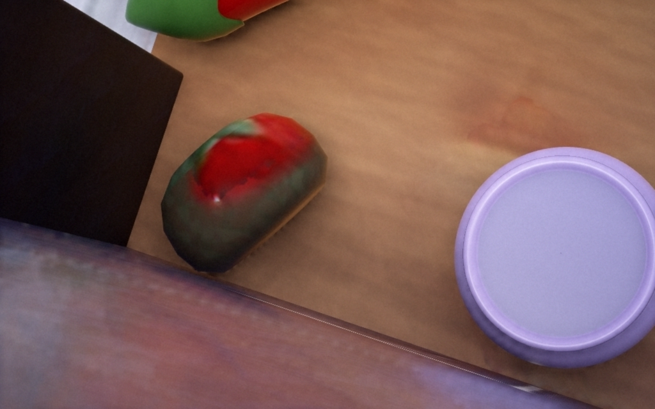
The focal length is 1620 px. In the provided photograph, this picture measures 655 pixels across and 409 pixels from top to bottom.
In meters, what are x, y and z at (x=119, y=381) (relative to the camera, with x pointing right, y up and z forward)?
(-0.014, -0.012, 0.112)

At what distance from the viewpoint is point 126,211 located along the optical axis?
0.398 m

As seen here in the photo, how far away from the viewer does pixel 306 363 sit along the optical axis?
0.637ft

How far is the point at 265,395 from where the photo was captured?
0.136 metres

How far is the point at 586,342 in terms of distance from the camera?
0.327 metres

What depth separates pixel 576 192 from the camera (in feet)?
1.090

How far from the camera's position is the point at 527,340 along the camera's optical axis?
330 mm

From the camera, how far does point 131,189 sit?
396 millimetres

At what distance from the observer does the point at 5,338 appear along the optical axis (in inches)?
4.53

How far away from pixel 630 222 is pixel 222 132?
0.096 metres

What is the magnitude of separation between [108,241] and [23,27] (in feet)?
0.295

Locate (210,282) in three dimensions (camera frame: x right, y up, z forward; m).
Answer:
(-0.026, -0.017, 0.356)

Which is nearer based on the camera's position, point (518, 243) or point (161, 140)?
point (518, 243)

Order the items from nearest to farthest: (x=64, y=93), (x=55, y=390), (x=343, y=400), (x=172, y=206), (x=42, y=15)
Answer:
(x=55, y=390), (x=343, y=400), (x=42, y=15), (x=64, y=93), (x=172, y=206)

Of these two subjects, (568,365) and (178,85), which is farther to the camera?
(178,85)

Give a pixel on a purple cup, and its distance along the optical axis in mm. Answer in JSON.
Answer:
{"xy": [535, 245], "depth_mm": 333}
